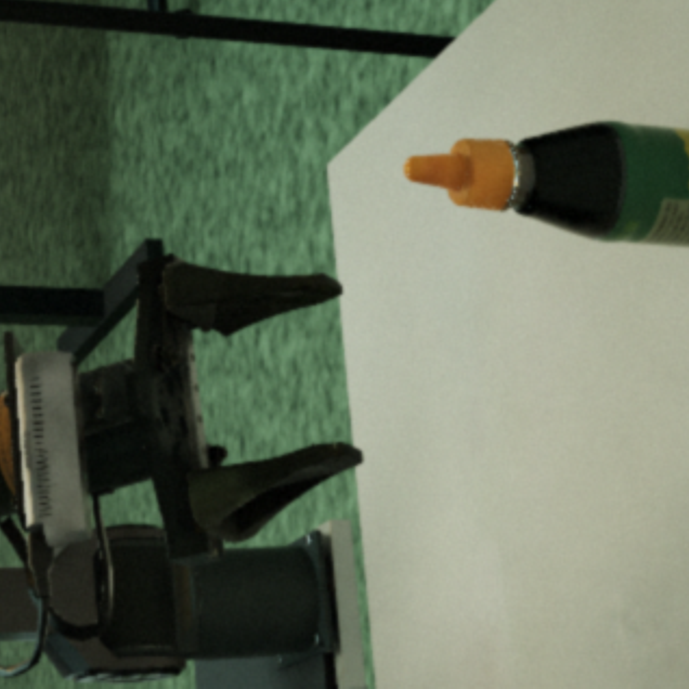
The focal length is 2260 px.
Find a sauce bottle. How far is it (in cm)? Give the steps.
Pixel: (657, 163)
Opposite edges: (638, 244), (646, 126)
Size in pixels = sqrt((646 - 638)**2 + (244 - 126)**2) = 118 px
Actual size ~ 5.4 cm
Distance = focal length * actual size / size in pixels = 2260 * 5.4 / 118 = 103.4 cm
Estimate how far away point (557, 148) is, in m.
1.01
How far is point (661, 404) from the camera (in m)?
1.14
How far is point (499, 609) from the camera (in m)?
1.29
